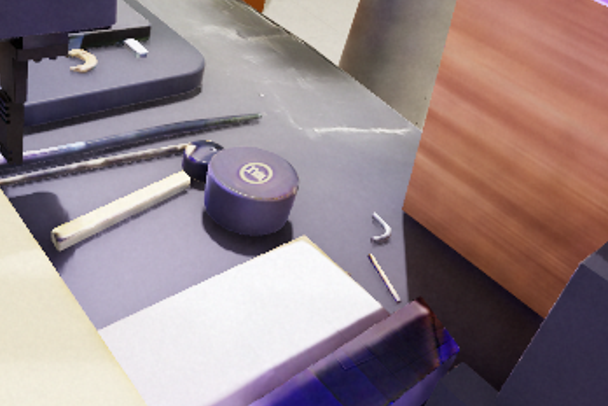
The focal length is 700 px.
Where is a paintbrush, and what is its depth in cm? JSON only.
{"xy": [152, 132], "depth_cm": 44.9}
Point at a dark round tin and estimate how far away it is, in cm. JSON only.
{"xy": [259, 188], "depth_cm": 38.6}
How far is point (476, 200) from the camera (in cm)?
38.0
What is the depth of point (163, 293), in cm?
34.6
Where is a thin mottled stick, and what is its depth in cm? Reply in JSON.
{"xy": [128, 156], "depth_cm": 42.5}
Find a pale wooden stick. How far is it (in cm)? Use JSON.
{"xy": [126, 210], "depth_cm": 38.2}
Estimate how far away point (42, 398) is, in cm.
24.7
